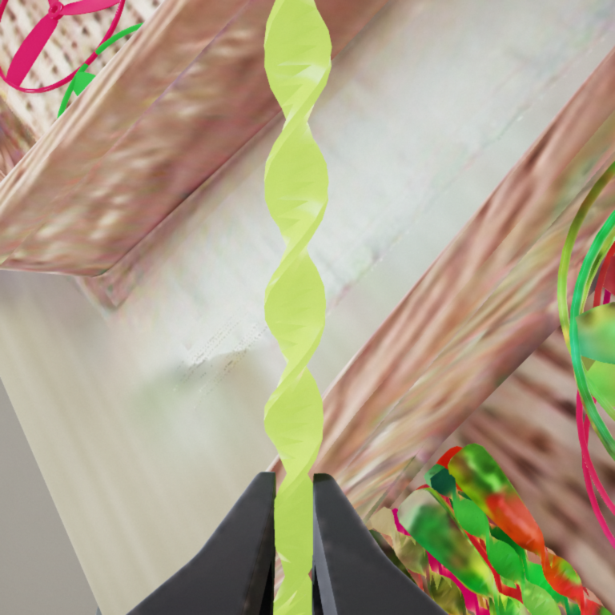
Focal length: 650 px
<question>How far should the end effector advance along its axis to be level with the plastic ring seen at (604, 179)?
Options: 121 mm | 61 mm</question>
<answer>121 mm</answer>
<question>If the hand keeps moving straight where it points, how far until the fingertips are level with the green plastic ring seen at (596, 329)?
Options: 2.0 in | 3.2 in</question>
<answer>3.2 in</answer>
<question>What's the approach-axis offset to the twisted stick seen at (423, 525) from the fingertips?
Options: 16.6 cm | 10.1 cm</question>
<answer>10.1 cm</answer>
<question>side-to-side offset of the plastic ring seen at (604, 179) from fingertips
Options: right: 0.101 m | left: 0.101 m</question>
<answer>right: 0.101 m</answer>
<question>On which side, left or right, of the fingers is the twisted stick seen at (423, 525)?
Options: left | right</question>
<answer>right</answer>
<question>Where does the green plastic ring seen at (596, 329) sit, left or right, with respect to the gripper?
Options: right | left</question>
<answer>right</answer>
